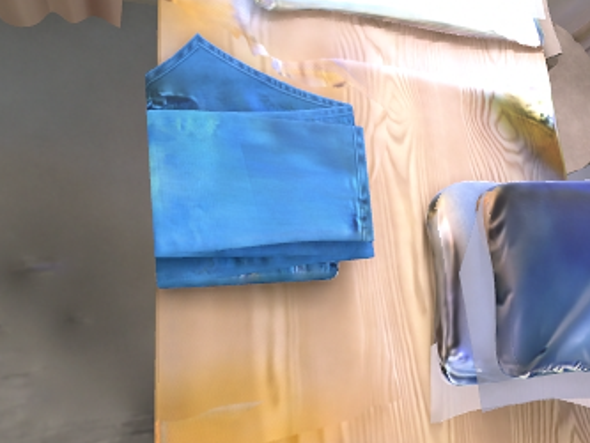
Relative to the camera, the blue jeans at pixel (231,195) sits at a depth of 501 mm.
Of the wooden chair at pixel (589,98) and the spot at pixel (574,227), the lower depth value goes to the spot at pixel (574,227).
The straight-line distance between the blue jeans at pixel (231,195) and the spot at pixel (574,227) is 426 mm.
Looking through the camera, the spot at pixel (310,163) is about 531 mm away.
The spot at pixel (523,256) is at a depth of 554 mm.
